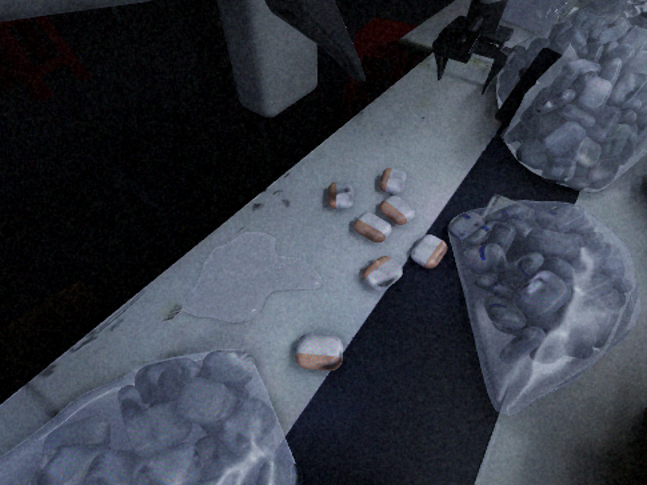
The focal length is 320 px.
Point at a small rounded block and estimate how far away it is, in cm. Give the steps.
Pixel: (316, 347)
Opposite edges: (296, 350), (342, 354)
Span in the image = sqrt((342 - 296)^2 + (354 - 350)^2) = 46 px
Actual span ≈ 6.0 cm
Depth = focal length * actual span / span in the image = 320 * 6.0 / 46 = 41.7 cm
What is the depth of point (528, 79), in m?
0.712
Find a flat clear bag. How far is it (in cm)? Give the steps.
Pixel: (219, 288)
Opposite edges: (182, 305), (288, 257)
Span in the image = sqrt((288 - 182)^2 + (305 - 257)^2) = 116 px
Actual span ≈ 16.9 cm
Depth = focal length * actual span / span in the image = 320 * 16.9 / 116 = 46.6 cm
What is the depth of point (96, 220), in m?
1.538
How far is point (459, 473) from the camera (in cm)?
36.4
